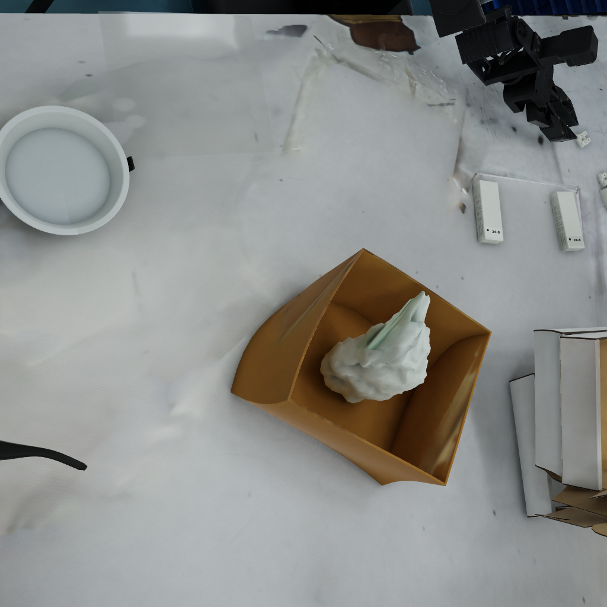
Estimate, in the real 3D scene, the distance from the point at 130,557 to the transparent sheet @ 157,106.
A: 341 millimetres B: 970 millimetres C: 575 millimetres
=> C
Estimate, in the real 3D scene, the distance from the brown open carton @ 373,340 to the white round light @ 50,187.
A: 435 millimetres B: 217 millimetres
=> A
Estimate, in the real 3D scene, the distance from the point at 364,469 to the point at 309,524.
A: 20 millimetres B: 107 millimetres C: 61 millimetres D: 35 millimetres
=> B
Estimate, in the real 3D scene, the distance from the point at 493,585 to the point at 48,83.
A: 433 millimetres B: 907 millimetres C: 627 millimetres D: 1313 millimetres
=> B
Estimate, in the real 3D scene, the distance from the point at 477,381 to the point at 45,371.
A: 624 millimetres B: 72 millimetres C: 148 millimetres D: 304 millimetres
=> A
